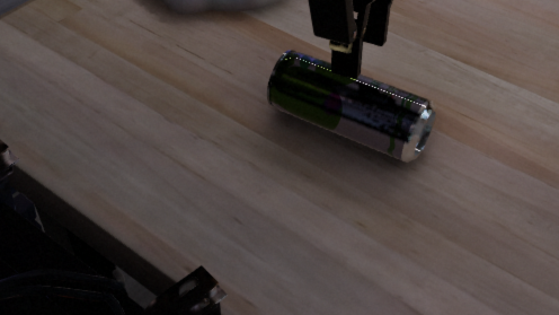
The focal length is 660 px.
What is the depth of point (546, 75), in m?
0.626
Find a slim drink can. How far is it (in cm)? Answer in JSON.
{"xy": [376, 103], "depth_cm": 52.6}
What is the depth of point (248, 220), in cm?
51.4
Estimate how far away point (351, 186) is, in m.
0.536
